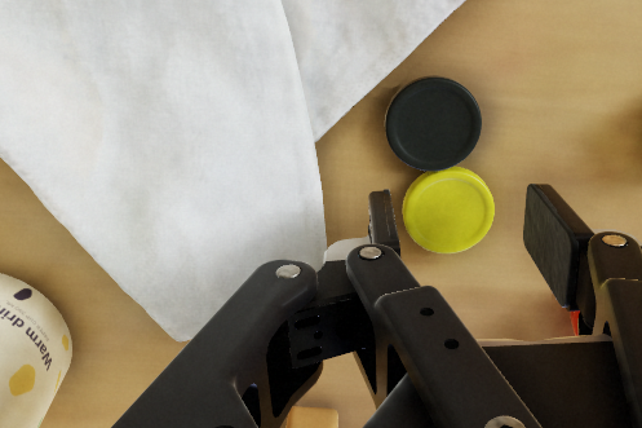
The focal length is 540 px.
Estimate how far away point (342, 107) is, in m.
0.167
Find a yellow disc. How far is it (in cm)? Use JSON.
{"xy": [447, 225], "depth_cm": 18.9}
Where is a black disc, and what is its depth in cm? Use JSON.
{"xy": [433, 107], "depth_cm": 17.5}
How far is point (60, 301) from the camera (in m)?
0.197
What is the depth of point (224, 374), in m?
0.086
